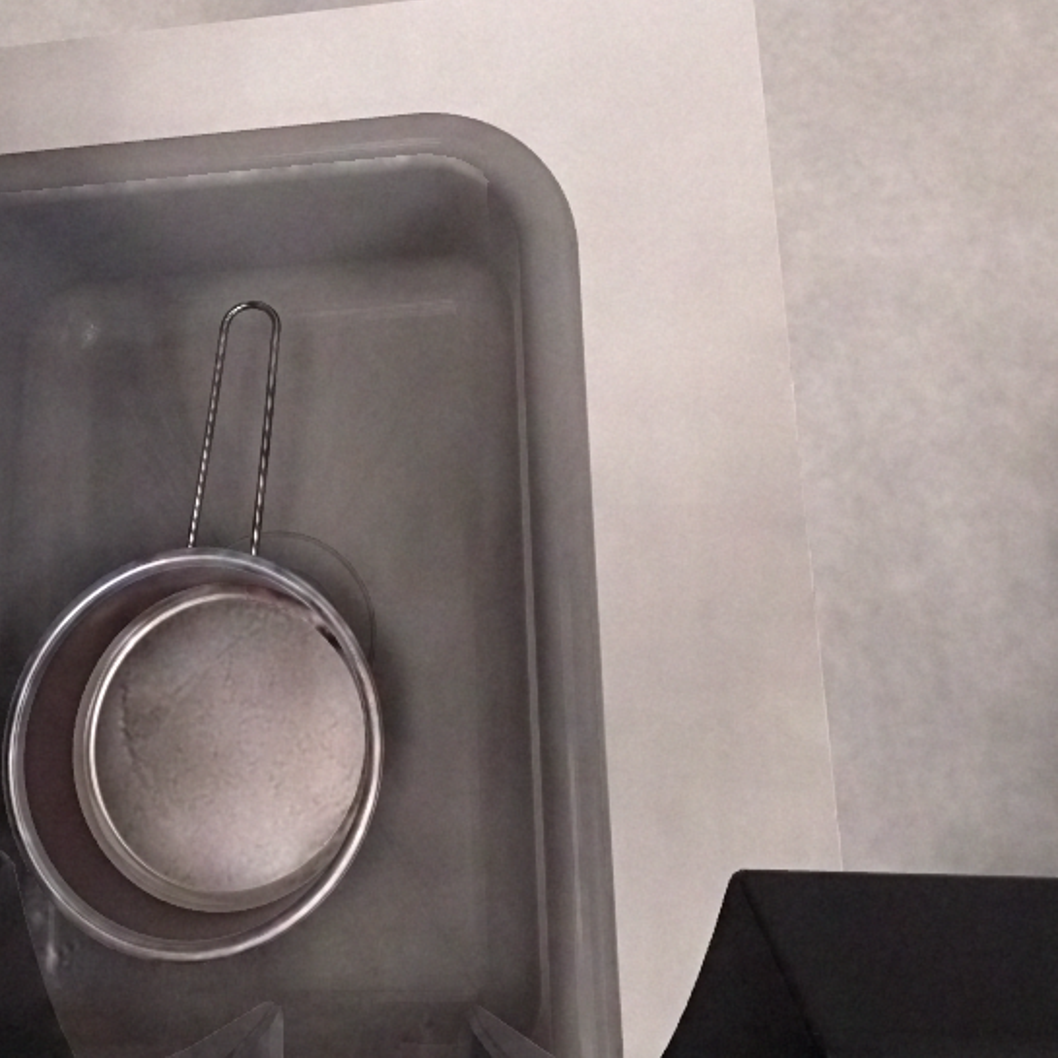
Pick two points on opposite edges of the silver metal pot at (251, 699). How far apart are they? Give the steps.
True size ~ 8.6 cm
Opposite edges: (101, 576), (384, 738)
Size in the image = sqrt((384 - 101)**2 + (738 - 576)**2) = 326 px
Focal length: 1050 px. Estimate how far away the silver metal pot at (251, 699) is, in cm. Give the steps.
Distance from the camera = focal length * true size / size in the image = 1050 * 8.6 / 326 = 27.7 cm
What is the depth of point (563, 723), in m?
0.22
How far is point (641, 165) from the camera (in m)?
0.25
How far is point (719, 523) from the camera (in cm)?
22.8
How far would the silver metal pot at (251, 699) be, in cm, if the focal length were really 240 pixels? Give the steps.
Distance from the camera = focal length * true size / size in the image = 240 * 8.6 / 326 = 6.3 cm
